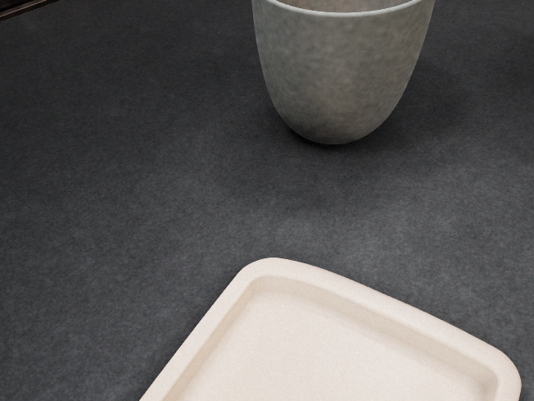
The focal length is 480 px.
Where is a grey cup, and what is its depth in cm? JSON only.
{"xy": [325, 10], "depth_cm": 32.7}
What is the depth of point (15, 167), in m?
0.327
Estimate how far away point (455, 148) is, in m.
0.318
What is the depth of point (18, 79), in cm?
39.7
